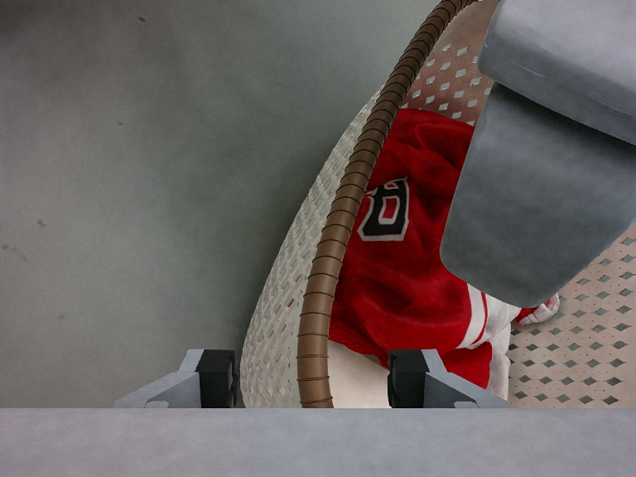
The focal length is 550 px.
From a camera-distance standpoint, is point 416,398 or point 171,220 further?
point 171,220

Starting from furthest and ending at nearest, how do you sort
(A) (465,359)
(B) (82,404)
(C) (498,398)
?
(A) (465,359)
(B) (82,404)
(C) (498,398)

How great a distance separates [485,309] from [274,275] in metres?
0.124

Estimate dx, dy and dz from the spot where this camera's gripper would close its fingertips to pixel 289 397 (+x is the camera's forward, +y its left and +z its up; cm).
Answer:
(5.5, 1.0, -2.6)

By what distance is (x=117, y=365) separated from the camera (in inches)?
11.97

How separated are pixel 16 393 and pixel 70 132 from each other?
0.149 metres

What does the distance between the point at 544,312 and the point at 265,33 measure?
28.8 cm

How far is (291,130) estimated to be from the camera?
15.56 inches

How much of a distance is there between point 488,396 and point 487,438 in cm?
3.1

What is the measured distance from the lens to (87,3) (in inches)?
13.72

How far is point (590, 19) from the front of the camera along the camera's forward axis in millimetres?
125

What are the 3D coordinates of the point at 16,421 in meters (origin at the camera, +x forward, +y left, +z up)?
(0.114, 0.063, -0.038)

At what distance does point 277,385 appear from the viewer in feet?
0.788

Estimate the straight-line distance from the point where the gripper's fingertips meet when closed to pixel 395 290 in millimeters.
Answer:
130

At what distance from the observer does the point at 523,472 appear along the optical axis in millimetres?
101

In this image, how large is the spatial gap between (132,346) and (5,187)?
0.112 meters

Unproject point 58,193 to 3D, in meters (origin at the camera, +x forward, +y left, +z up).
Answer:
(0.312, 0.148, 0.026)

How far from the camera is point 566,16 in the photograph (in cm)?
12.6

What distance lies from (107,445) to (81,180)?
0.804 feet

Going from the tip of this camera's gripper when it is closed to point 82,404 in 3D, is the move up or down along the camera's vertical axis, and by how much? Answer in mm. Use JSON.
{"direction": "down", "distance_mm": 47}

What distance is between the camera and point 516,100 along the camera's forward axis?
0.486 ft

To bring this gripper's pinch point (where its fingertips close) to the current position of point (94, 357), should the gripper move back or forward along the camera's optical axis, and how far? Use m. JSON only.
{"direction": "forward", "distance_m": 0.125}

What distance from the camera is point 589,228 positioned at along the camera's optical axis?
0.488ft

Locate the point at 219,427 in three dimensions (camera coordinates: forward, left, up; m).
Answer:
(0.113, 0.020, -0.039)

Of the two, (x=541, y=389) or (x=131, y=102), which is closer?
(x=131, y=102)

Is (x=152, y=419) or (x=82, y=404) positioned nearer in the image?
(x=152, y=419)

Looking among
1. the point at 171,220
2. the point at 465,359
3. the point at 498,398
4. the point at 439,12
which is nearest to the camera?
the point at 498,398
